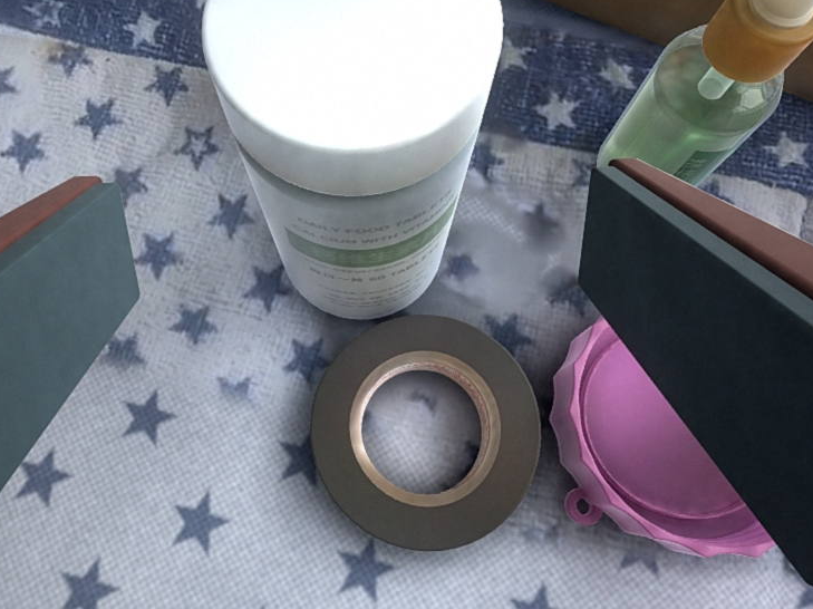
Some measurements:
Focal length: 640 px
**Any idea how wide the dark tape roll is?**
6.1 cm.

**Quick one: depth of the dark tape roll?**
17.6 cm.

